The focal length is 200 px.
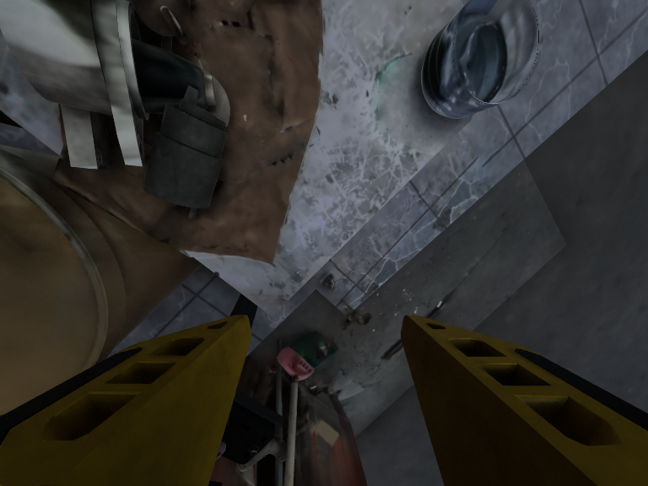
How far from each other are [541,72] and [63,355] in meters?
1.431

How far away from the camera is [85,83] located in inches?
4.82

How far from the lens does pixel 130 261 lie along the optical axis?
0.269 metres

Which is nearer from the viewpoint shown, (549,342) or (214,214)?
(214,214)

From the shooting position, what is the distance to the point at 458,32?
0.194 meters

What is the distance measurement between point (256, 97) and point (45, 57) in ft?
0.434

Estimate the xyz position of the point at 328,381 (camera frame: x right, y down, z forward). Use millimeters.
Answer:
(23, 675, 968)

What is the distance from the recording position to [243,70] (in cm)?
19.3

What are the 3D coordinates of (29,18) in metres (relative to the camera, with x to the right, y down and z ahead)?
(-0.150, -0.115, 0.102)

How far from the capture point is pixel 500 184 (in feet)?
2.874

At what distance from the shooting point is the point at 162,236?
21.7 cm

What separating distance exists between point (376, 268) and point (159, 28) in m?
0.780

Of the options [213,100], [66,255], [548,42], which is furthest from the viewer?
[548,42]

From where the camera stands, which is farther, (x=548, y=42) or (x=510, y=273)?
(x=510, y=273)

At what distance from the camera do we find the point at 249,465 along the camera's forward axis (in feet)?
1.642

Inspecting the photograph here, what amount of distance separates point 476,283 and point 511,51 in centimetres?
103.8

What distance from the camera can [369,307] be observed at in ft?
2.986

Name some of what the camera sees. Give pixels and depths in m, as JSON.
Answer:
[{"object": "dark grey solenoid", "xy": [183, 183], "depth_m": 0.166}, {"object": "round translucent container", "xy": [462, 50], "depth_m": 0.198}, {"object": "pale metal housing", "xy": [110, 56], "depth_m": 0.121}]
